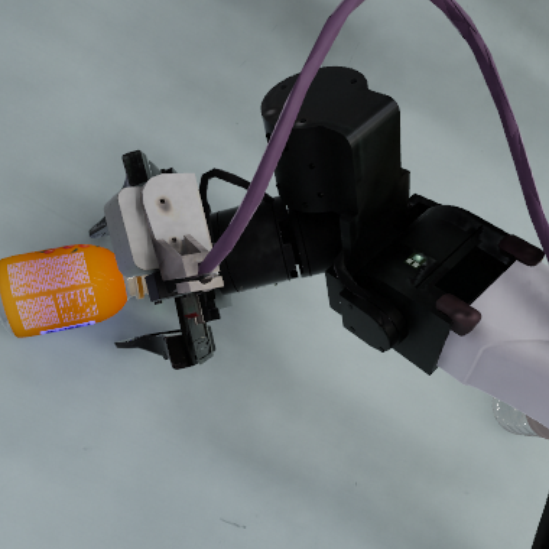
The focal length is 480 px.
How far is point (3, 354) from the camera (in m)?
0.41
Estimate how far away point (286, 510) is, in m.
0.45
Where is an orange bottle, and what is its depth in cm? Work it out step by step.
Position in the image: (88, 275)
Opposite edges: (62, 247), (77, 327)
Apparent size = sqrt((77 - 62)^2 + (327 - 247)^2) = 81 px
Physical size ≈ 6.4 cm
Depth = focal length * physical size / apparent size = 480 * 6.4 / 81 = 37.9 cm
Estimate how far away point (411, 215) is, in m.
0.30
